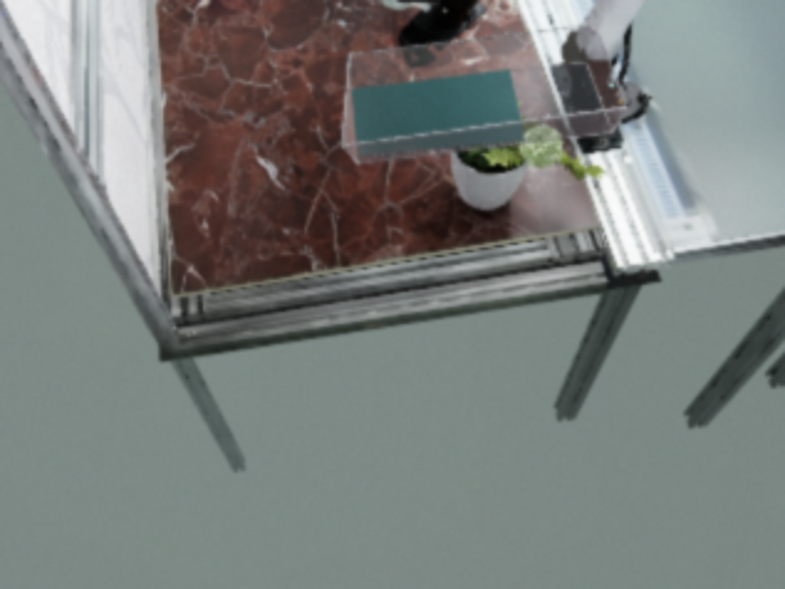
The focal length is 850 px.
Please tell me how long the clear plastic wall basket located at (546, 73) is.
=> 332 millimetres
